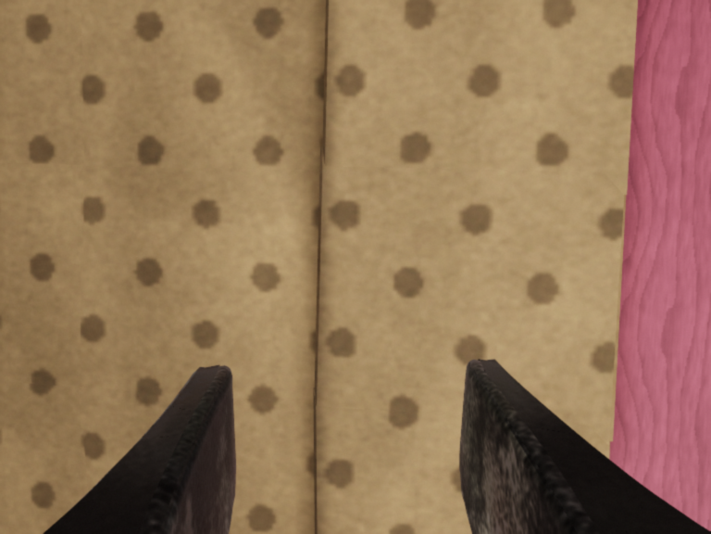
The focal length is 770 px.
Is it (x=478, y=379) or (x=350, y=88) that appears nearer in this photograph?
(x=478, y=379)

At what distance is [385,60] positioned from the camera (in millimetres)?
209

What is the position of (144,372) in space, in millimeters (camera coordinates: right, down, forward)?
(-64, 32, 233)

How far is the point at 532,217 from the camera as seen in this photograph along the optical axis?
0.675 feet

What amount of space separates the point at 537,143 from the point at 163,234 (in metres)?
0.110

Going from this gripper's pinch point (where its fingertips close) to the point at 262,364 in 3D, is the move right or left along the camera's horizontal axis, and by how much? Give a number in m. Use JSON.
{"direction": "left", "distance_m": 0.027}

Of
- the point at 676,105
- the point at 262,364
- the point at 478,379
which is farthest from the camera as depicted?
the point at 262,364

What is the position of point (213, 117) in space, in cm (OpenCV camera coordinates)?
(-4.1, -4.3, 22.3)

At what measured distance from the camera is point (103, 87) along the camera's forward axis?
0.748 ft

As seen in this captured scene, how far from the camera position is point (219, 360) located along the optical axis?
229 millimetres

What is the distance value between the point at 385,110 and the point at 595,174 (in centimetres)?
5.8

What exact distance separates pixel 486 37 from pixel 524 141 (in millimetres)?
29

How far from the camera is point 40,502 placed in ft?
0.795

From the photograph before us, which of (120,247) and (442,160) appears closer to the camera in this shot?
(442,160)

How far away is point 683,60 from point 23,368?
0.694ft

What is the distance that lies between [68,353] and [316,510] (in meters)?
0.089

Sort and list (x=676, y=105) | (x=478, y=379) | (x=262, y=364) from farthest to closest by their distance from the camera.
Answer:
1. (x=262, y=364)
2. (x=676, y=105)
3. (x=478, y=379)

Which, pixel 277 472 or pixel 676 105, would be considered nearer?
pixel 676 105

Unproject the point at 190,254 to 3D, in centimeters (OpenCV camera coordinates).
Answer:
(-4.9, -0.4, 22.8)

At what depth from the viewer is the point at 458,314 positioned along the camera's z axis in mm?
211

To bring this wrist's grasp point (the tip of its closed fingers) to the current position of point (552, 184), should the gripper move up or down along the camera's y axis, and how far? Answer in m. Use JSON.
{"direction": "up", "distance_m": 0.042}

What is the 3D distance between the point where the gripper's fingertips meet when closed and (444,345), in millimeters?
104

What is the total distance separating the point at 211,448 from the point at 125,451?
159mm

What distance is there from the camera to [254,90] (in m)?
0.220

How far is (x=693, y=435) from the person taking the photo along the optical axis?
212 mm

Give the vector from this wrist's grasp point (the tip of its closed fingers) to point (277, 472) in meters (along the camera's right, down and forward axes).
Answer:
(-0.022, 0.041, 0.117)

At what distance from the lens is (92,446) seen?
9.38 inches
